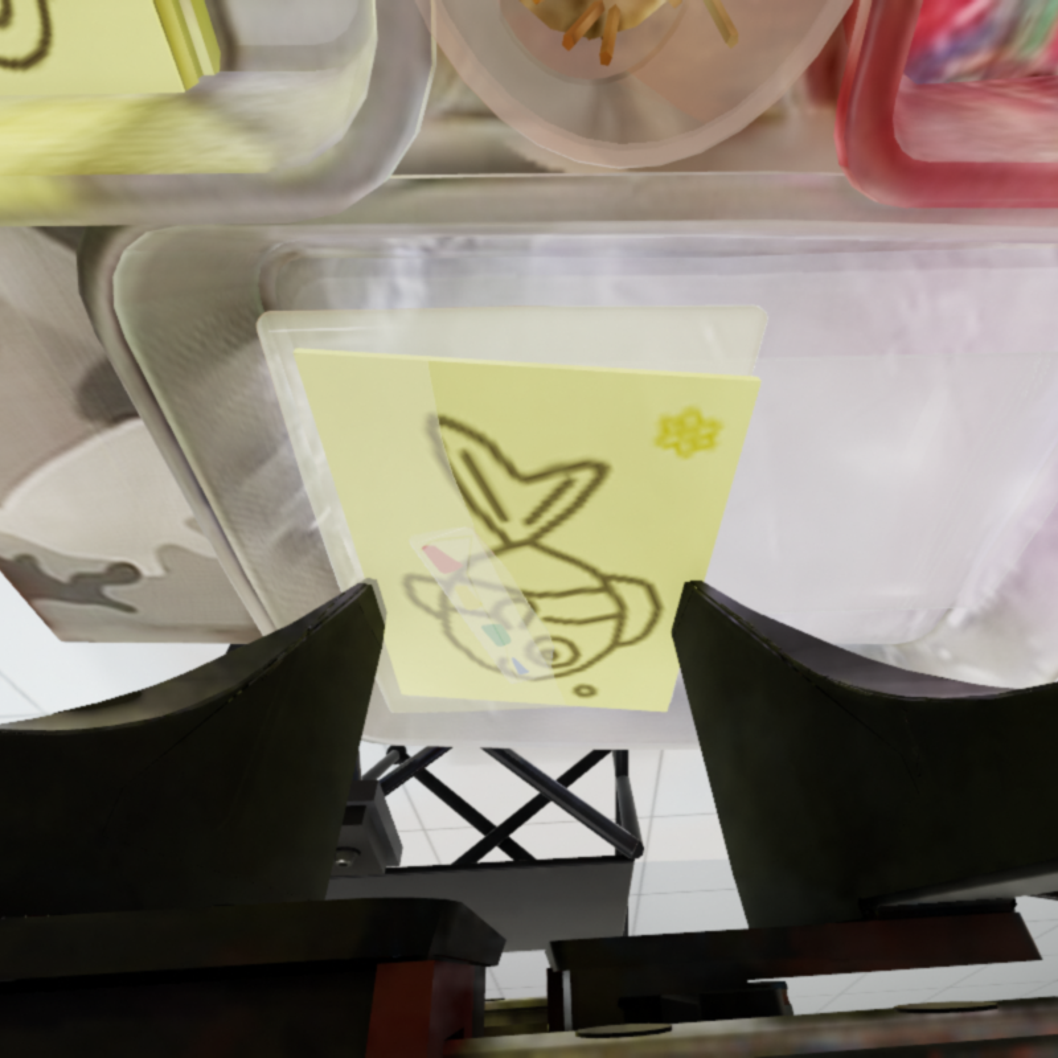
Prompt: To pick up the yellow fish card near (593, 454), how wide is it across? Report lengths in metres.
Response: 0.090

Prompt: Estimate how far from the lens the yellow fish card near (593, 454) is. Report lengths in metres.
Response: 0.112

